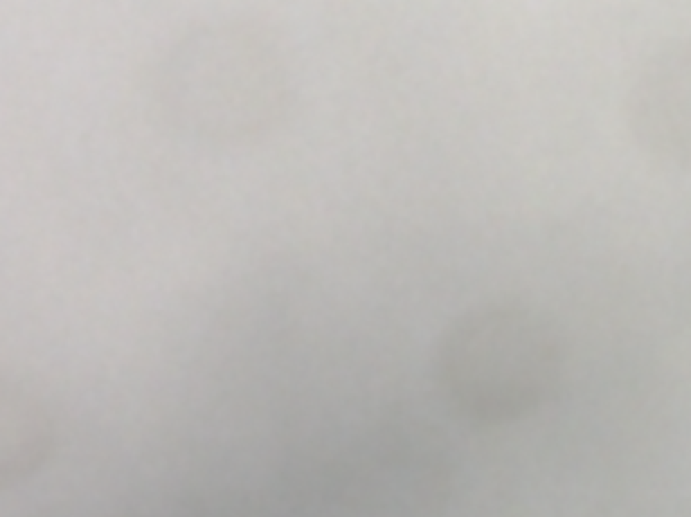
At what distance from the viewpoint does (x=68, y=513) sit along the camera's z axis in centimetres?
6.4

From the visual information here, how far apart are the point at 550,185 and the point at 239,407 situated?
1.9 cm

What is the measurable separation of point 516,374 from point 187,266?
0.017 m

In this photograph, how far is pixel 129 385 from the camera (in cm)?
6.2

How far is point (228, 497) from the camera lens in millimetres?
64

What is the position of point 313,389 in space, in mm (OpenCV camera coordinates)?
(-2, 7, 63)

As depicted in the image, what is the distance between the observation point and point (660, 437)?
6.5 cm

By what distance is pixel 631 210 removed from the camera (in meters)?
0.061

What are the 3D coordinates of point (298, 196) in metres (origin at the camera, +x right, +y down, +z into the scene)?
(-0.002, -0.003, 0.059)

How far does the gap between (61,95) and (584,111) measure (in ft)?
0.080

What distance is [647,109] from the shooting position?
59mm

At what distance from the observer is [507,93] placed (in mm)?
58

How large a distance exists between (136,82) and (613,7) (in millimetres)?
22

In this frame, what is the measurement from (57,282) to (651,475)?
0.032 metres

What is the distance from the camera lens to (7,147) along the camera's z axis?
0.188 ft

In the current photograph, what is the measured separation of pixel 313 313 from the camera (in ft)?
0.201

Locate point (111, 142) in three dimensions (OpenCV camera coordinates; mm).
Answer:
(-11, -5, 58)
